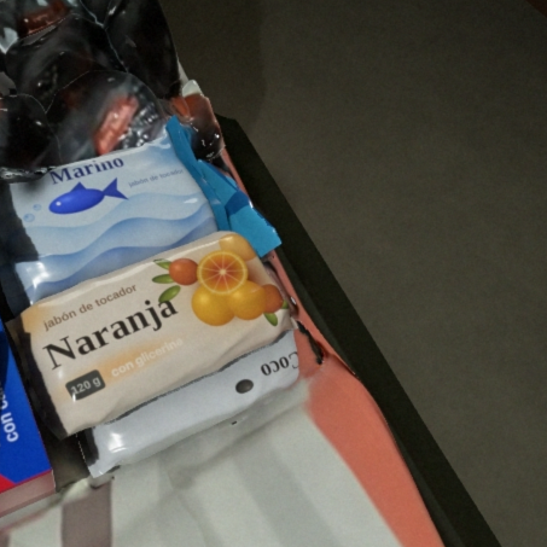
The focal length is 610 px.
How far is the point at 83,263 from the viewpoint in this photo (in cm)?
26.5

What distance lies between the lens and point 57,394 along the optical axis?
0.747ft

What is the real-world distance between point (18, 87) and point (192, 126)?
0.308 ft

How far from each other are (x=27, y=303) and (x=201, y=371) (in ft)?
0.26

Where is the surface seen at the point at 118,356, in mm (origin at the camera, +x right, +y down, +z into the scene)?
(-60, 32, 236)

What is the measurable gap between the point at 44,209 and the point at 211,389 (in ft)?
0.36

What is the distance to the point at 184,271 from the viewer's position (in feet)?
0.86

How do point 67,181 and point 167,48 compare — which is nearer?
point 67,181

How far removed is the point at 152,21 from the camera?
35.4 cm

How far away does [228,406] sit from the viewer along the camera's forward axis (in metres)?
0.27

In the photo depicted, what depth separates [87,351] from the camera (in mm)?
234

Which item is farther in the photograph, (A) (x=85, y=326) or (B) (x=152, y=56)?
(B) (x=152, y=56)

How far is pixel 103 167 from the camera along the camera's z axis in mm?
290

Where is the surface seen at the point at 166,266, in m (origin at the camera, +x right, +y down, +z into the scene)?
(-0.046, -0.003, 0.260)

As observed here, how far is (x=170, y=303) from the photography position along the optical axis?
25.2 centimetres

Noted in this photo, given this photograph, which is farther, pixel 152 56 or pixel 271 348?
pixel 152 56

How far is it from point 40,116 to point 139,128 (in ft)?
0.16
